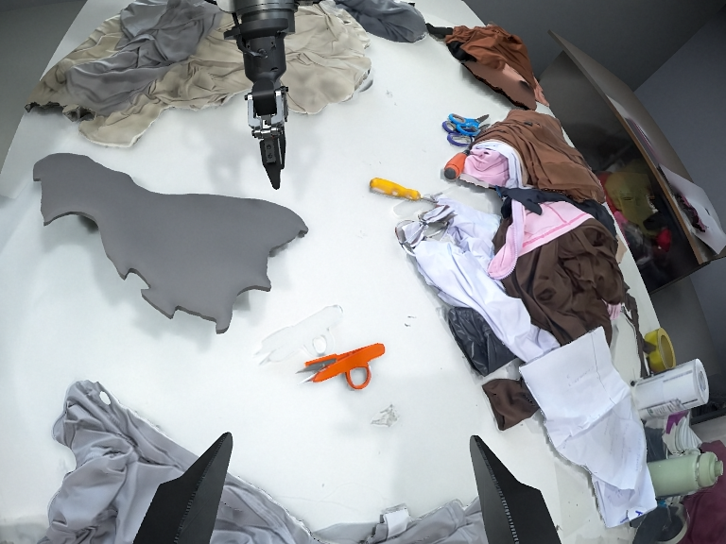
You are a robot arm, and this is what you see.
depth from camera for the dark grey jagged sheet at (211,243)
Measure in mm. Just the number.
353
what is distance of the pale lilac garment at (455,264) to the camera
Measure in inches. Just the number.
19.9
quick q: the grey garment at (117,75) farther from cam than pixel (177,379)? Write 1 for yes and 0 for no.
1
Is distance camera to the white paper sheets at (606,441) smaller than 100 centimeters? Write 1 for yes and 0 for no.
1
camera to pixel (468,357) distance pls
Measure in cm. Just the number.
50.4
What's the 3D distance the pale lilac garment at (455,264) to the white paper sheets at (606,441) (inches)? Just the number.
17.1
